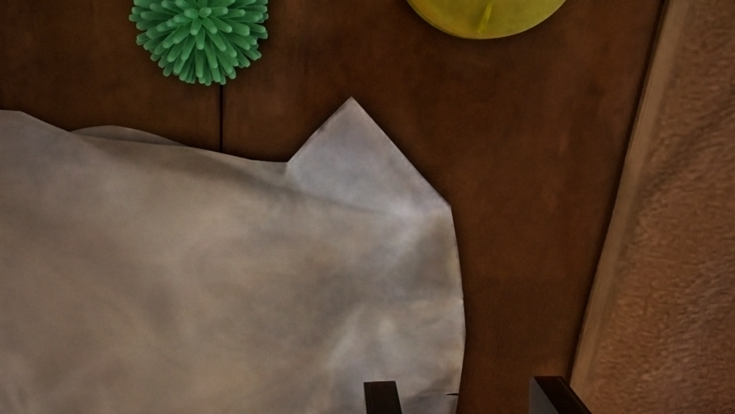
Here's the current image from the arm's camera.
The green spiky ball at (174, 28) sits 131 millimetres from the gripper's fingertips.
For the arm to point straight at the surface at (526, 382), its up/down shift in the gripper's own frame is 37 millimetres down.
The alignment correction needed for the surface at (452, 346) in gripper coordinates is 14 millimetres right and 17 millimetres down.
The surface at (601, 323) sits 118 millimetres from the gripper's fingertips.
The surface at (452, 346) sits 97 millimetres from the gripper's fingertips.
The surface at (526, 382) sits 122 millimetres from the gripper's fingertips.
